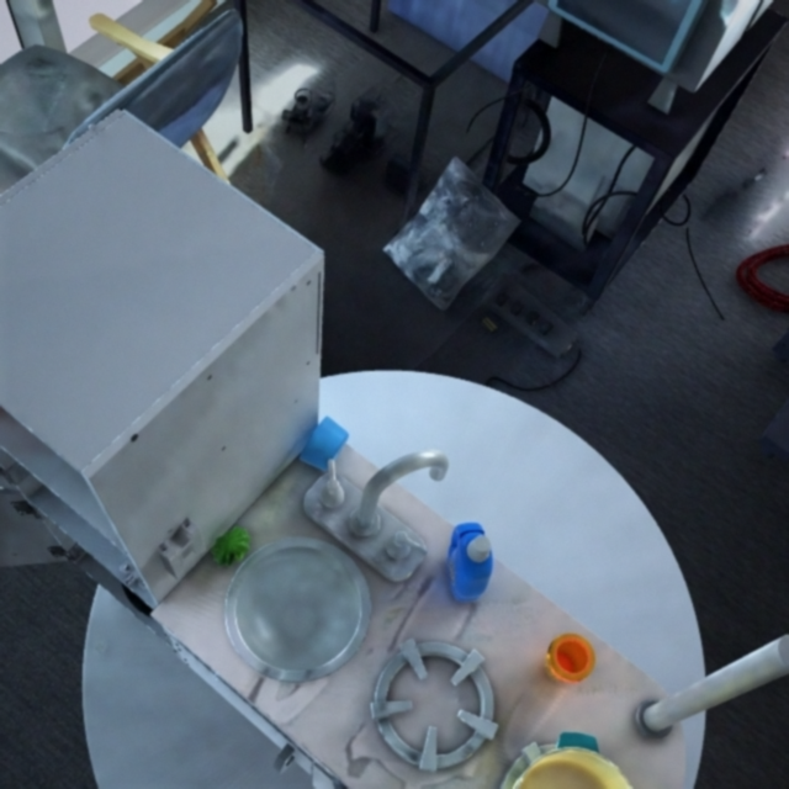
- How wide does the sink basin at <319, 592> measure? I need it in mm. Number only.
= 166
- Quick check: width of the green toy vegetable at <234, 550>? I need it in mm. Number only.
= 47
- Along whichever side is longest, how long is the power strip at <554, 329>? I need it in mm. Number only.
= 287
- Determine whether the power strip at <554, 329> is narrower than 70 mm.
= no
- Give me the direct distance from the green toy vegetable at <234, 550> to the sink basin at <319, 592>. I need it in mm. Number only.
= 130
